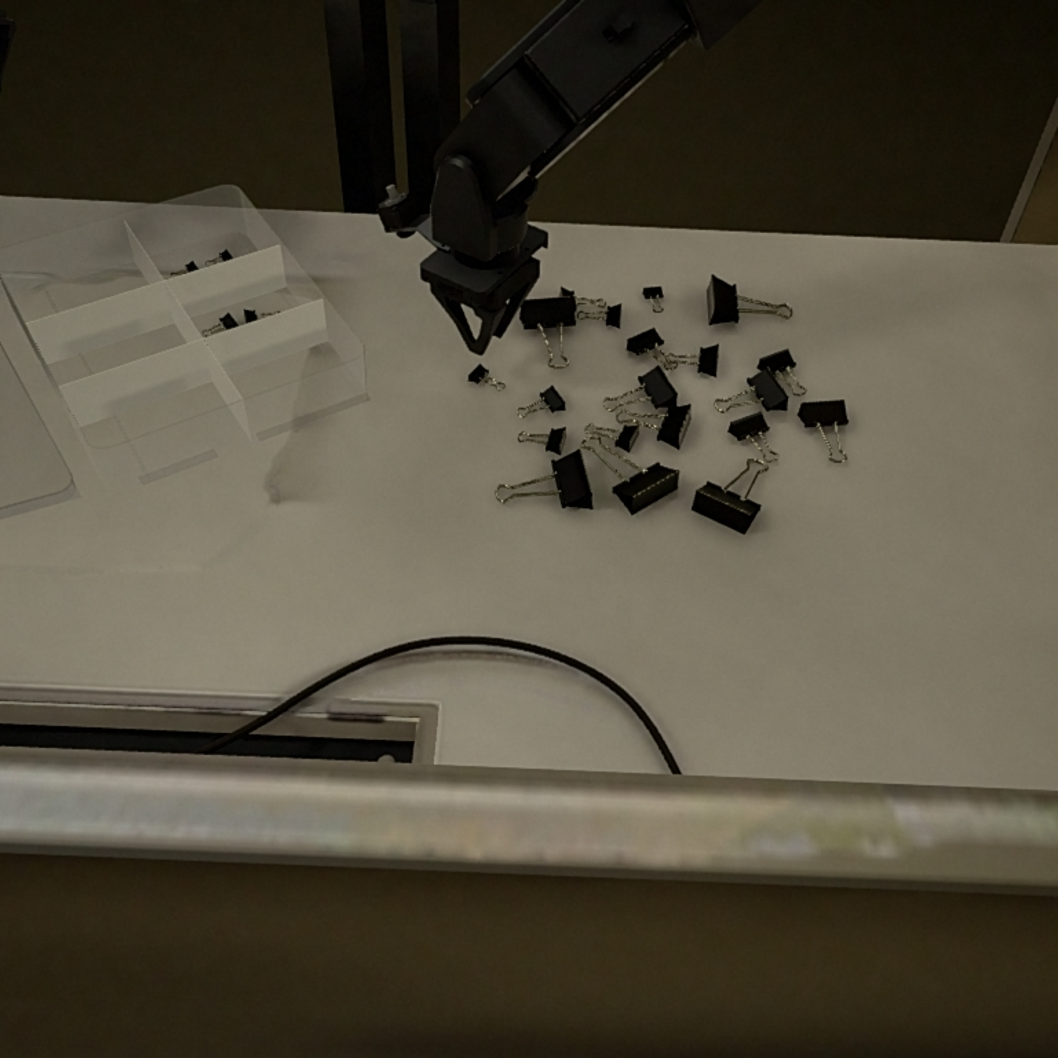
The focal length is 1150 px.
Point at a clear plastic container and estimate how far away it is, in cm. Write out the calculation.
Location: (313, 365)
Endpoints: (46, 376), (311, 277)
Size in the image = √((311 - 46)² + (376 - 277)²) = 283 px
Actual size ≈ 25.4 cm
Depth = focal length · actual size / size in the image = 1150 · 25.4 / 283 = 103.2 cm
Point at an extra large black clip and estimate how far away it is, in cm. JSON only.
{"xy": [565, 317], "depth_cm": 109.5}
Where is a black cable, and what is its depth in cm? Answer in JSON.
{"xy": [577, 664], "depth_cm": 83.2}
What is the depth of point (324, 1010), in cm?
62.6
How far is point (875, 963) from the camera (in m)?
0.55
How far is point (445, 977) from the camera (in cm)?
58.4
